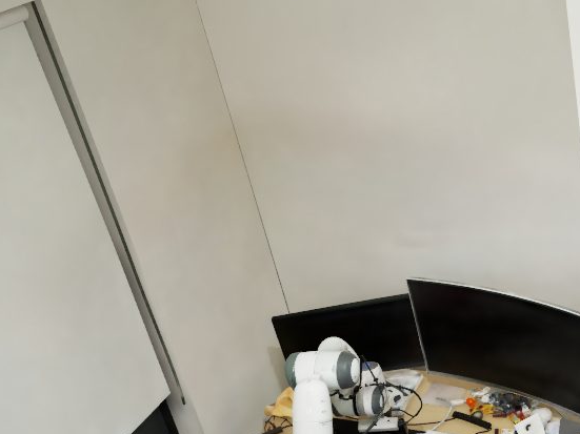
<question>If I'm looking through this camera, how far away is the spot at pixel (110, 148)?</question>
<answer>It's 2.66 meters away.</answer>
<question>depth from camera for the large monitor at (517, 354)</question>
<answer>Its depth is about 2.67 meters.</answer>
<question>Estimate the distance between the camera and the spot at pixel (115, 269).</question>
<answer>2.80 meters.</answer>
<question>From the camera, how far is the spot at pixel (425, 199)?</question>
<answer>It's about 2.93 meters away.</answer>
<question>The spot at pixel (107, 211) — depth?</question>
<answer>Somewhere near 2.73 meters.</answer>
